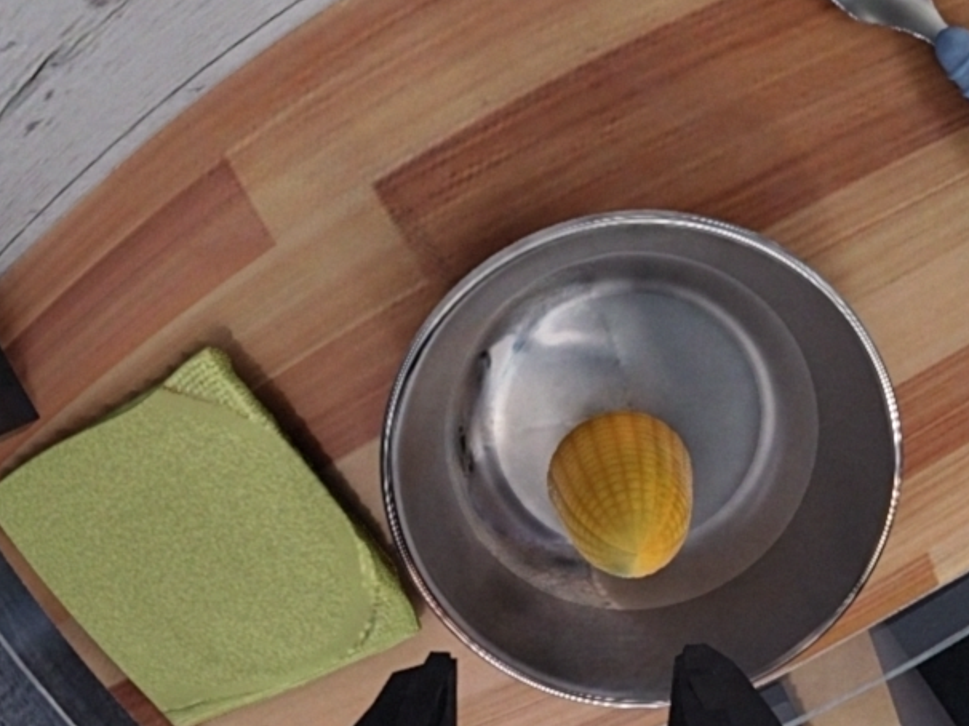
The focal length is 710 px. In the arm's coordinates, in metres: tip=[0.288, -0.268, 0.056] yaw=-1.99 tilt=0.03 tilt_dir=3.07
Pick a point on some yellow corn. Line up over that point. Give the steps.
Yellow corn: at (616, 499)
Spot straight below the gripper: (555, 553)
Gap right in the picture ≈ 0.013 m
Gap up in the picture ≈ 0.031 m
Picture right, in the arm's axes = (cos(yaw), sin(yaw)) = (cos(-1.99), sin(-1.99)) = (-0.407, -0.913)
Picture up, in the arm's axes = (-sin(yaw), cos(yaw)) = (0.913, -0.407)
Move = gap right · picture right + gap up · picture up = 0.013 · (-0.407, -0.913) + 0.031 · (0.913, -0.407) = (0.023, -0.024) m
Goal = tip + move = (0.288, -0.268) + (0.023, -0.024) = (0.311, -0.292) m
Length of the move = √(0.023² + (-0.024)²) = 0.033 m
Lined up before the move (within 0.02 m)? 0.033 ≥ 0.02, so no
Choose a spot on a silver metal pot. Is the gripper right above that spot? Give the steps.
Silver metal pot: at (782, 483)
Spot straight below the gripper: (555, 553)
Gap right in the picture ≈ 0.063 m
Gap up in the picture ≈ 0.023 m
Picture right, in the arm's axes = (cos(yaw), sin(yaw)) = (cos(-1.99), sin(-1.99)) = (-0.407, -0.913)
Picture up, in the arm's axes = (-sin(yaw), cos(yaw)) = (0.913, -0.407)
Move = gap right · picture right + gap up · picture up = 0.063 · (-0.407, -0.913) + 0.023 · (0.913, -0.407) = (-0.005, -0.067) m
Goal = tip + move = (0.288, -0.268) + (-0.005, -0.067) = (0.283, -0.335) m
Length of the move = √((-0.005)² + (-0.067)²) = 0.067 m
Lined up (within 0.02 m)? 0.067 ≥ 0.02, so no
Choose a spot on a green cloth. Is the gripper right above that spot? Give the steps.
Green cloth: at (144, 530)
Spot straight below the gripper: (555, 553)
Gap right in the picture ≈ -0.126 m
Gap up in the picture ≈ 0.006 m
Picture right, in the arm's axes = (cos(yaw), sin(yaw)) = (cos(-1.99), sin(-1.99)) = (-0.407, -0.913)
Picture up, in the arm's axes = (-sin(yaw), cos(yaw)) = (0.913, -0.407)
Move = gap right · picture right + gap up · picture up = -0.126 · (-0.407, -0.913) + 0.006 · (0.913, -0.407) = (0.057, 0.113) m
Goal = tip + move = (0.288, -0.268) + (0.057, 0.113) = (0.345, -0.155) m
Length of the move = √(0.057² + 0.113²) = 0.127 m
Lined up (within 0.02 m)? 0.127 ≥ 0.02, so no
